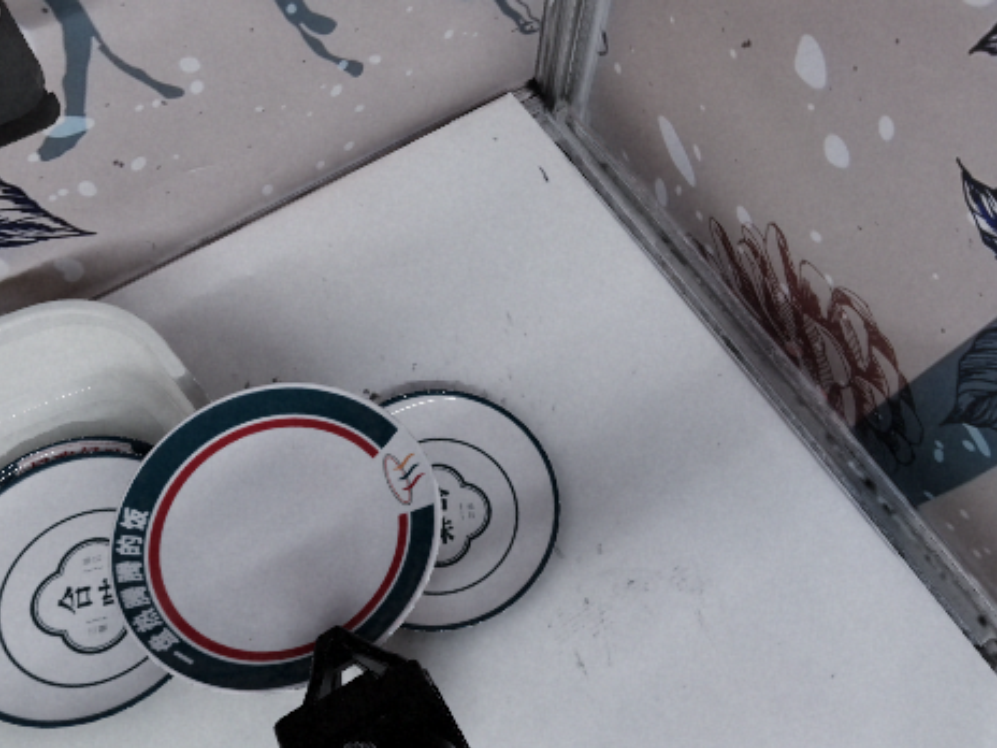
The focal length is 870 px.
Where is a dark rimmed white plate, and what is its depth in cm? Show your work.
Position in the image: (342, 501)
Edge pixels: (201, 408), (326, 631)
Apparent size = sqrt((326 - 201)^2 + (631 - 408)^2) = 256 px
Actual size ≈ 15.2 cm
Depth = focal length * actual size / apparent size = 870 * 15.2 / 256 = 51.7 cm
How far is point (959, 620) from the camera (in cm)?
72.0
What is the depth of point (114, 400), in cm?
63.7
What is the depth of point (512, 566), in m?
0.627
